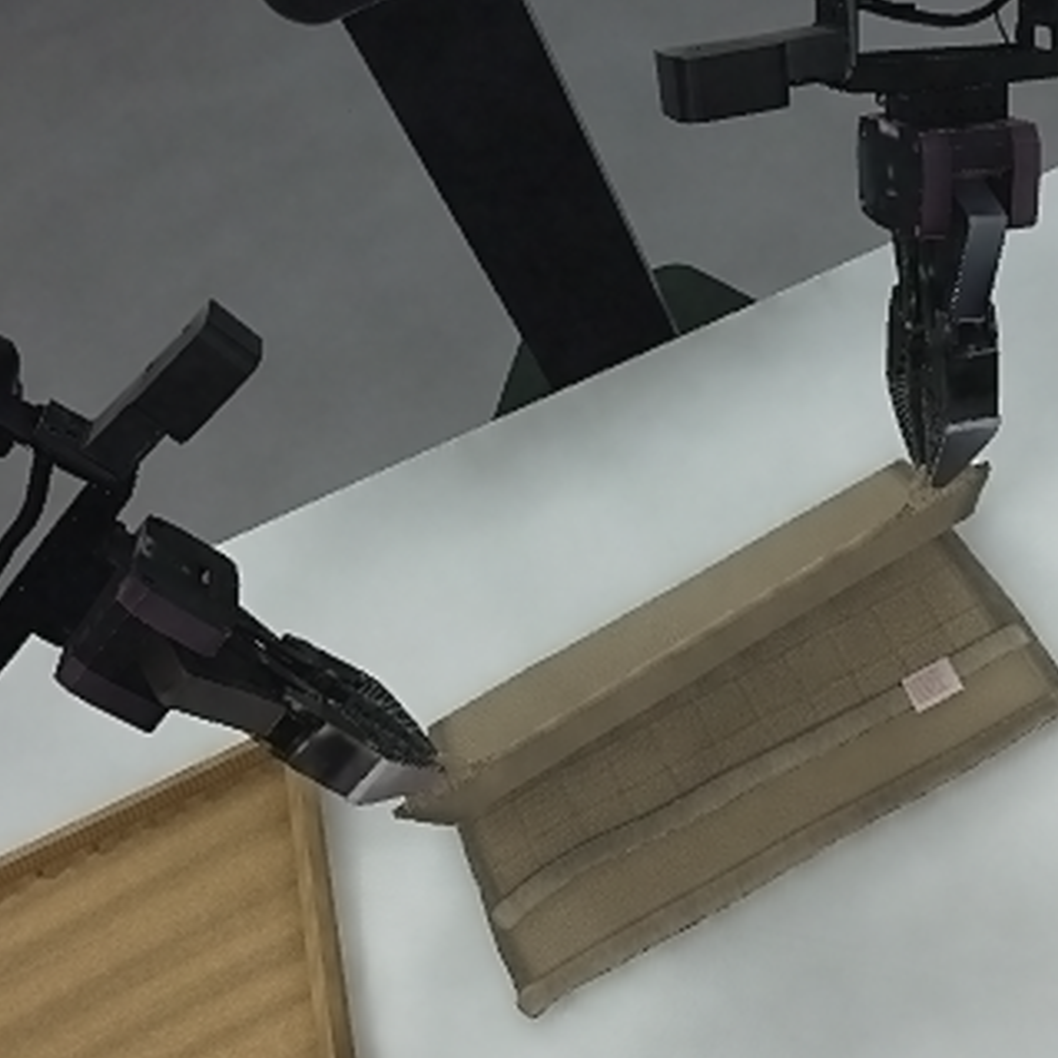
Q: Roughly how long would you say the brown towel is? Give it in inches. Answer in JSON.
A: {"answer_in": 13.2}
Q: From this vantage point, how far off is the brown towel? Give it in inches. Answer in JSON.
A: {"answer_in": 30.6}
